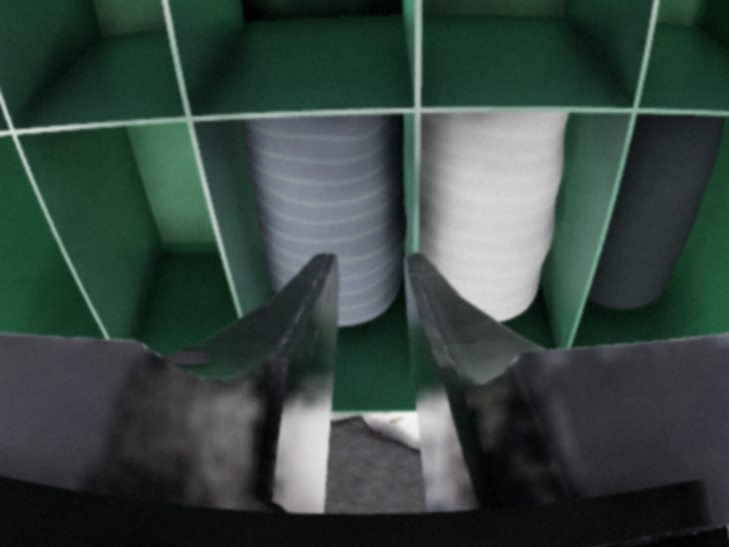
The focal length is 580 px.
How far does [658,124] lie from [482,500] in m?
0.15

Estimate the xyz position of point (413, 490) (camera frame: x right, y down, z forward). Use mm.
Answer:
(40, 181, 458)

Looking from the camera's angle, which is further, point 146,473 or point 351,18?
point 351,18

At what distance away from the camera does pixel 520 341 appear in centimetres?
8.7

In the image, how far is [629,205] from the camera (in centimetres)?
18.4

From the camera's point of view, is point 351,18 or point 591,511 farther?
point 351,18

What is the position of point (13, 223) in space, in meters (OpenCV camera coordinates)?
(-0.157, -0.018, 0.226)

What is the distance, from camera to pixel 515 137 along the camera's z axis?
162 millimetres

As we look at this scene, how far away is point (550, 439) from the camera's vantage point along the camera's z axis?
34 millimetres

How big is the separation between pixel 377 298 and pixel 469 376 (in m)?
0.15

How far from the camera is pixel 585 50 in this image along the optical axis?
0.17 meters

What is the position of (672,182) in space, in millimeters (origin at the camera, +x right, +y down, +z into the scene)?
(102, -28, 170)

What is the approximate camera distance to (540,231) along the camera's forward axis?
0.637 feet

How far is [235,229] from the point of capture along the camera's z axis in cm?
19.2

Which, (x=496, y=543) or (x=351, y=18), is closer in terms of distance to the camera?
(x=496, y=543)

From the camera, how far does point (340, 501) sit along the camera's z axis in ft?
1.56

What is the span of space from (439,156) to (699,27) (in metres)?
0.12

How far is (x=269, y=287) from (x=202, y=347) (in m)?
0.16

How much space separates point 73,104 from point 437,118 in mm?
112

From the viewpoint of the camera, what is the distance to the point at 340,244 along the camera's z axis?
19.3 cm

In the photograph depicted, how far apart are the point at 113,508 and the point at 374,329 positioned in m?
0.21
